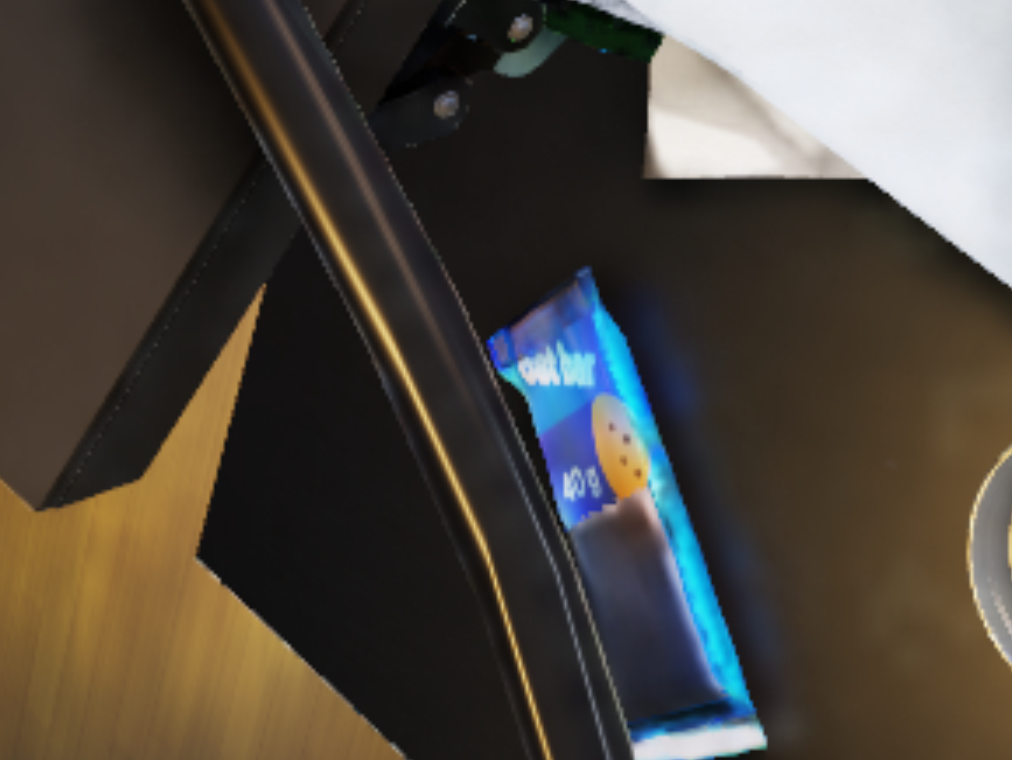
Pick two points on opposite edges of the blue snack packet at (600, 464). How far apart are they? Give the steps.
Actual span: about 14.3 cm
Edges: (541, 297), (704, 759)
Apparent span = sqrt((704 - 541)^2 + (759 - 297)^2) = 490 px
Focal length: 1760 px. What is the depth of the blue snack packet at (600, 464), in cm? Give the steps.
Depth = focal length * actual span / apparent span = 1760 * 14.3 / 490 = 51.4 cm
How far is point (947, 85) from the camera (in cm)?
43.5
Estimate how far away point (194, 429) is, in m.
1.908
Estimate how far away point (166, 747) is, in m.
2.012
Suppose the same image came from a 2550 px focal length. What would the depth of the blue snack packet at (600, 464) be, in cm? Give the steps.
Depth = focal length * actual span / apparent span = 2550 * 14.3 / 490 = 74.4 cm
